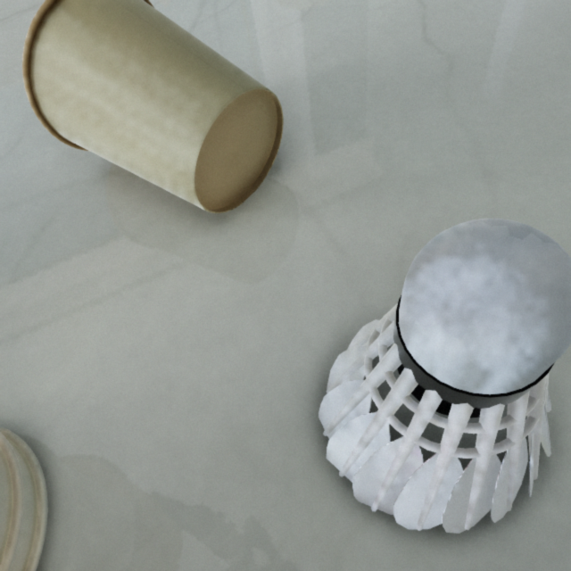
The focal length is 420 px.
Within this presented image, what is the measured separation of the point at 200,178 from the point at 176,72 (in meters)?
0.036

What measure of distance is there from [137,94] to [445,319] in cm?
13.4

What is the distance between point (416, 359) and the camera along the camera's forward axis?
2.88 inches

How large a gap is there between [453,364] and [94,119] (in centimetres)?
15.4

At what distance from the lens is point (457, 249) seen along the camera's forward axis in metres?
0.062

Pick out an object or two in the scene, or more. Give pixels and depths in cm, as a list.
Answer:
- white shuttlecock (482, 318): 5.8 cm
- brown cup (134, 91): 14.7 cm

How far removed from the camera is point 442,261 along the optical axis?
0.206 feet

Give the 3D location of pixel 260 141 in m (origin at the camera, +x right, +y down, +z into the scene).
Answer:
(-0.010, -0.060, 0.175)

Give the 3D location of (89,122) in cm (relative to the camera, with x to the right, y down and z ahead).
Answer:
(-7.4, -6.2, 16.0)

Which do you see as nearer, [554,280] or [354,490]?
[554,280]

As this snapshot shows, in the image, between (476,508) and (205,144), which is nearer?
(476,508)

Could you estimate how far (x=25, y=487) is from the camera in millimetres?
124

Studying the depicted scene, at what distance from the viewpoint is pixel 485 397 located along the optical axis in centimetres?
6.9

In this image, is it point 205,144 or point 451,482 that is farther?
point 205,144

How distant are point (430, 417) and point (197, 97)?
0.399 feet

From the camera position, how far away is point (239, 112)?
0.154 m

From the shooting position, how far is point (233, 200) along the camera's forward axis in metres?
0.183

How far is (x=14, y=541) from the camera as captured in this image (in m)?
0.111
